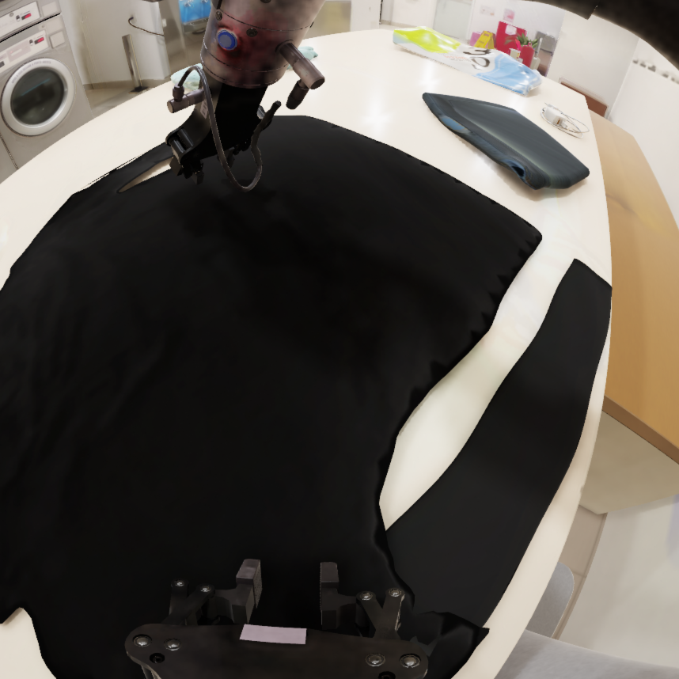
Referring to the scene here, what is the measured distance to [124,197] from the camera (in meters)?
0.30

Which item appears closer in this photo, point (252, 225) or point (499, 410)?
point (499, 410)

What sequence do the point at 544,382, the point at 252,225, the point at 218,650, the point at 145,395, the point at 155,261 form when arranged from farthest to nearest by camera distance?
1. the point at 252,225
2. the point at 155,261
3. the point at 544,382
4. the point at 145,395
5. the point at 218,650

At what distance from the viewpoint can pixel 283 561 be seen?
0.494 feet

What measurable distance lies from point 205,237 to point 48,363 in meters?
0.17

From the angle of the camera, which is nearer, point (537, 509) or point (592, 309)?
point (537, 509)

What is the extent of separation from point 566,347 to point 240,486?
25.1cm

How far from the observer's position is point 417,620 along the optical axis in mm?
135

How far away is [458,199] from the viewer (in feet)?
1.04

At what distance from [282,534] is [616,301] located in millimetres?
793

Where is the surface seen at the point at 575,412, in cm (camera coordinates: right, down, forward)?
(17.0, 5.2, 20.3)

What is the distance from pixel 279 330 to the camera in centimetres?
22.3

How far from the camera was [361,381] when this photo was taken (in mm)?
208

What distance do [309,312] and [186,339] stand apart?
86mm

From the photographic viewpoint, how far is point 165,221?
11.04 inches

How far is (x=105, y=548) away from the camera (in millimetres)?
141

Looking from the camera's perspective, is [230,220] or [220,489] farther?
[230,220]

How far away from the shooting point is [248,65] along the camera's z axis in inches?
5.55

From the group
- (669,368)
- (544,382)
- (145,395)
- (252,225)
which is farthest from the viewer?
(669,368)

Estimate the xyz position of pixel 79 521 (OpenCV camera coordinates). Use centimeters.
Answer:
(-15.7, 11.2, 14.5)

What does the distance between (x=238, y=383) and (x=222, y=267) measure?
10.1cm

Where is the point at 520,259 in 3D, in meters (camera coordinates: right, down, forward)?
(0.166, -0.073, 0.279)

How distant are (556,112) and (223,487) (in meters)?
0.86
